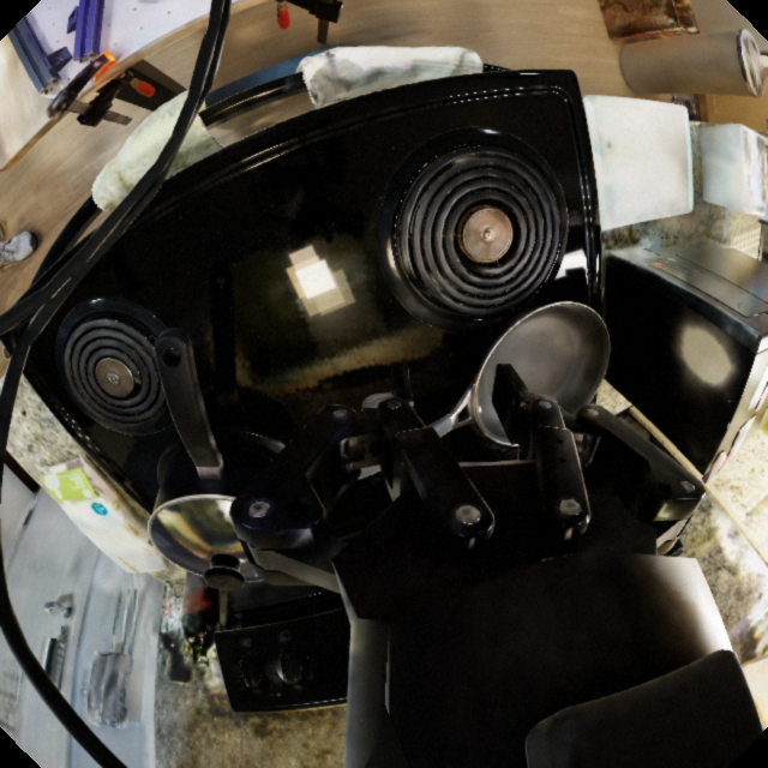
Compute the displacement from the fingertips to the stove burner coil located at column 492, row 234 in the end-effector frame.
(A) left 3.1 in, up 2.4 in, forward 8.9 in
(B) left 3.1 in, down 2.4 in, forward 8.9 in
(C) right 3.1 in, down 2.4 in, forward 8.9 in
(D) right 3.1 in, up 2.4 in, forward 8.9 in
(D)
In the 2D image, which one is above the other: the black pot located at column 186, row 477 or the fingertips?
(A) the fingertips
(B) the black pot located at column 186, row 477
(A)
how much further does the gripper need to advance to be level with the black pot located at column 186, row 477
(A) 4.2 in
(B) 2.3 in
(A)
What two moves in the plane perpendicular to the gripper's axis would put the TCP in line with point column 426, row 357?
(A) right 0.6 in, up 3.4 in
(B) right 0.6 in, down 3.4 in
(B)
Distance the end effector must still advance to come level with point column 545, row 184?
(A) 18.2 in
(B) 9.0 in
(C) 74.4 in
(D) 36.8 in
(B)
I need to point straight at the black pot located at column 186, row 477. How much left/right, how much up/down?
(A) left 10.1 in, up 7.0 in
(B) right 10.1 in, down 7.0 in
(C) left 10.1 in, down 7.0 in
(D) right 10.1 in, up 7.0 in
(C)
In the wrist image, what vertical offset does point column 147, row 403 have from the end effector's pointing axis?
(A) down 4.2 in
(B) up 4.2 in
(A)
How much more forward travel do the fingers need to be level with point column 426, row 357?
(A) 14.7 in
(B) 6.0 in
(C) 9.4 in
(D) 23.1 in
(C)
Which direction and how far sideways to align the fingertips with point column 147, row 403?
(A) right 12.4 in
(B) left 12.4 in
(B)
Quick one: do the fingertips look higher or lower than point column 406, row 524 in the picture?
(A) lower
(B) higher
(B)
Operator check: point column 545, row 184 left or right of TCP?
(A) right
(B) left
(A)
